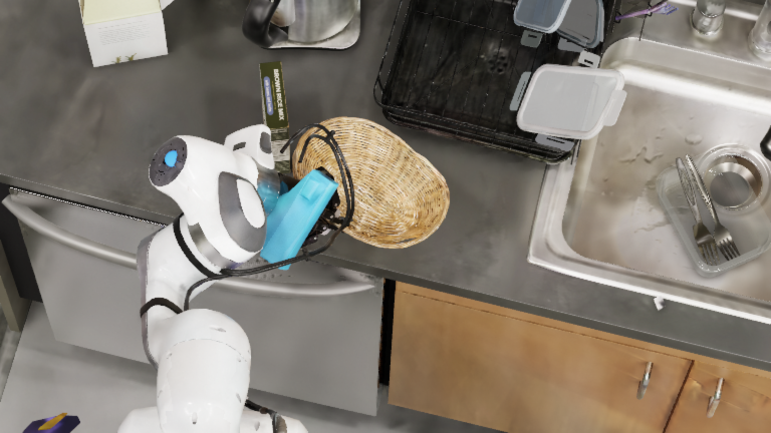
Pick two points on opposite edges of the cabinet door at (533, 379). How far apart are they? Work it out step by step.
Actual size: about 45.4 cm
Edges: (391, 346), (670, 412)
Size in pixels = sqrt((670 - 391)^2 + (412 - 346)^2) = 287 px
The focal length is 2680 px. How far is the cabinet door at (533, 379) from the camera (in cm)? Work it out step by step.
Depth = focal length * actual size / size in pixels = 2680 * 45.4 / 287 = 423.9 cm
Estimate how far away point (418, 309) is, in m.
4.065
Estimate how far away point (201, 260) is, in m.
3.388
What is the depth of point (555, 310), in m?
3.849
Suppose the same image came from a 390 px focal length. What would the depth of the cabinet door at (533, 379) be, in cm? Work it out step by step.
Depth = focal length * actual size / size in pixels = 390 * 45.4 / 287 = 61.7 cm
